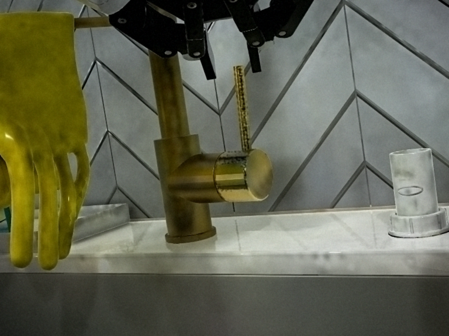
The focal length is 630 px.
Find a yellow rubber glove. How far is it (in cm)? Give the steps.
Position in the image: (36, 104)
Edges: (45, 11), (45, 270)
Size in pixels = 270 − 11 = 259 px
True size ≈ 20.1 cm
Depth = focal length × true size ÷ size in pixels = 630 × 20.1 ÷ 259 = 48.9 cm
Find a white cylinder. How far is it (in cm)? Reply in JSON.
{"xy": [413, 214], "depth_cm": 45.6}
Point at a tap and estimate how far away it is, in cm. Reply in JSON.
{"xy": [192, 172], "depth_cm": 54.1}
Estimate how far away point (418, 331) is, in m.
0.425
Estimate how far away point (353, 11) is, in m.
0.564
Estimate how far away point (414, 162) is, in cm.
45.1
